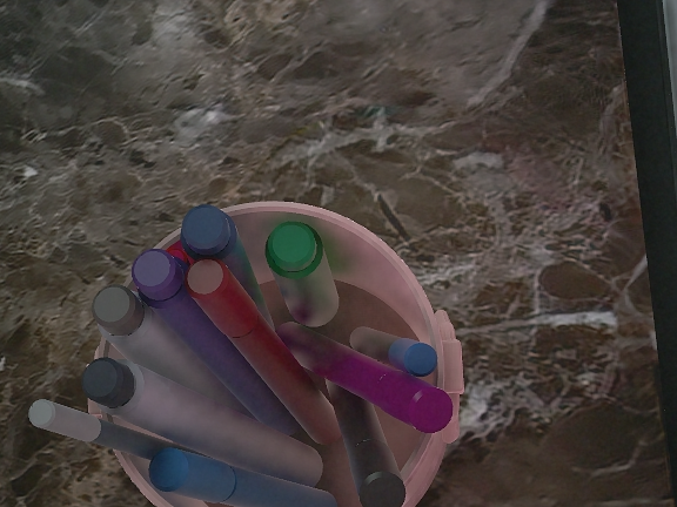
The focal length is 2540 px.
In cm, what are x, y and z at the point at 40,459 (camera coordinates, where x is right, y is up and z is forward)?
(-9.2, -6.4, 78.7)

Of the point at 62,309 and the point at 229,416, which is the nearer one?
the point at 229,416

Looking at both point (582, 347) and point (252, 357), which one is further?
point (582, 347)

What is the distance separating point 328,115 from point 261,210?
0.123 meters

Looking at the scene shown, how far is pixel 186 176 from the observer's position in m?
0.798

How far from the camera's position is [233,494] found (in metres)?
0.706

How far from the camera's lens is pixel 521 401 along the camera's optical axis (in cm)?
78.0

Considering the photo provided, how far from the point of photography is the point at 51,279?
0.796 metres

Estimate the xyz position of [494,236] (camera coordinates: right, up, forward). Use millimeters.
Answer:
(48, 5, 788)

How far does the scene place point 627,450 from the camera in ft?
2.547

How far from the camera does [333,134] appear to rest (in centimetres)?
79.6

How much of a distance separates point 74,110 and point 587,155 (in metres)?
0.162

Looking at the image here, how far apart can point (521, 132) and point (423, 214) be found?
4.0 cm

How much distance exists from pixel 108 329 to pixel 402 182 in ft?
0.536

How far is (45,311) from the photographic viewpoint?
79.4 centimetres

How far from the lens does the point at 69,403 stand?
2.590ft

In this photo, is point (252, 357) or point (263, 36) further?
point (263, 36)
